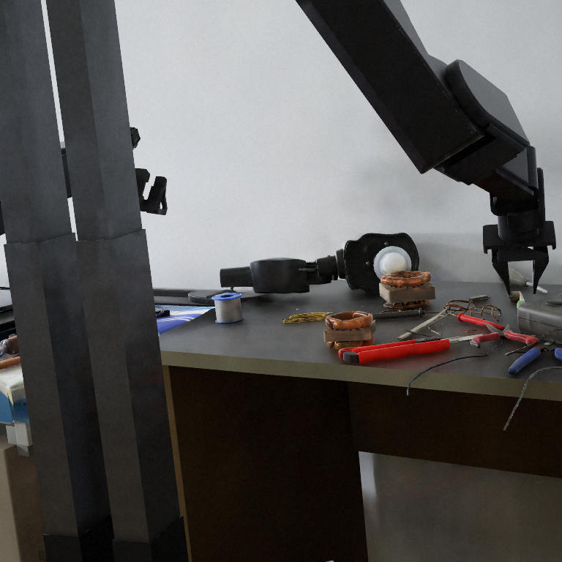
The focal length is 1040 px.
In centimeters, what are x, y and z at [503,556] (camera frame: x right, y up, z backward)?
(41.1, -50.8, -191.3)

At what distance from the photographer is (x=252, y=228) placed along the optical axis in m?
2.090

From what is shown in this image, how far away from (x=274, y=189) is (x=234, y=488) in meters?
0.628

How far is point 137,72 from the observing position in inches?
85.81

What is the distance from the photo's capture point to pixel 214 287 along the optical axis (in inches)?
85.80

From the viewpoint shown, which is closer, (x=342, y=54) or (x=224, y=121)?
(x=342, y=54)

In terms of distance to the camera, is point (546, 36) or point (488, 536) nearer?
point (546, 36)

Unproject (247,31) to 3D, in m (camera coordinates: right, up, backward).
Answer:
(-0.064, 0.482, -2.002)

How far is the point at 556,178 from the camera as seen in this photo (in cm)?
171.2

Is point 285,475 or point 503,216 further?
point 285,475

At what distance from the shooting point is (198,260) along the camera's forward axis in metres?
2.189

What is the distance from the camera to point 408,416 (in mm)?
1910

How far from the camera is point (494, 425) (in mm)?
1813

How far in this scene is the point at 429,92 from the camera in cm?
114.3

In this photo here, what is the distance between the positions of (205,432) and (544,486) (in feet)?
2.081

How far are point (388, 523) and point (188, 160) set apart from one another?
83.9 centimetres

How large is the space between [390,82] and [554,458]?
0.874m
